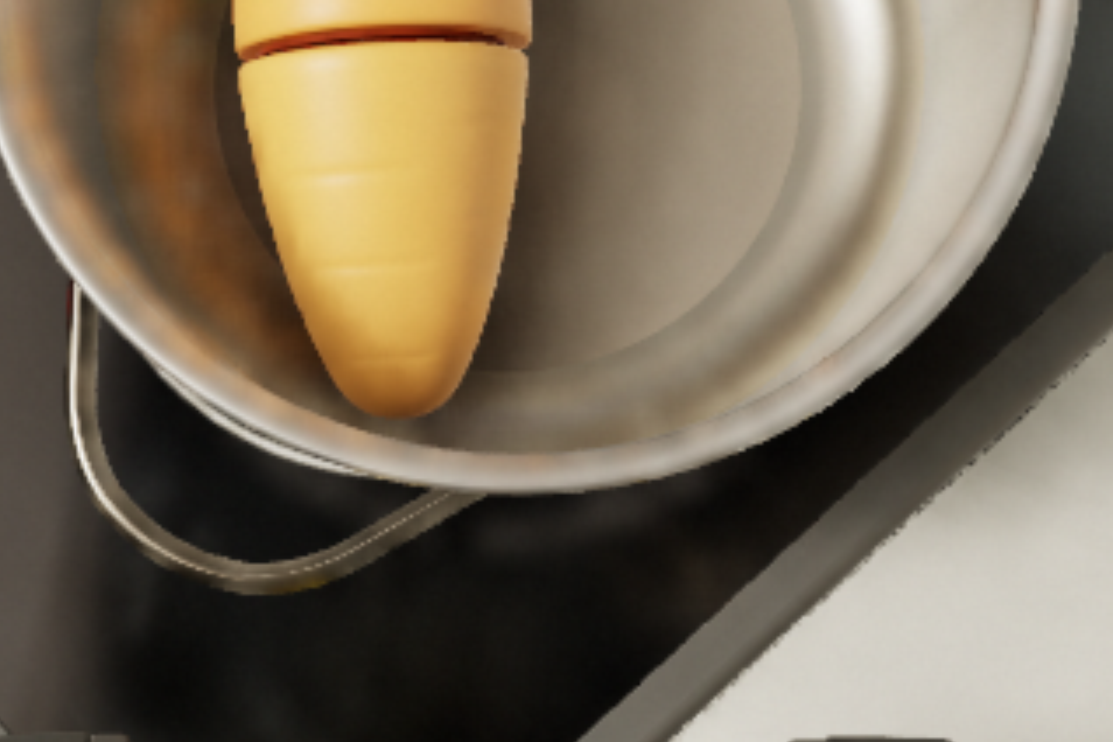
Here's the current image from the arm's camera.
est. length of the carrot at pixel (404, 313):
4.6 centimetres.
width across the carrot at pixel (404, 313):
2.9 centimetres.
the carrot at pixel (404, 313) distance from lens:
21.7 centimetres.
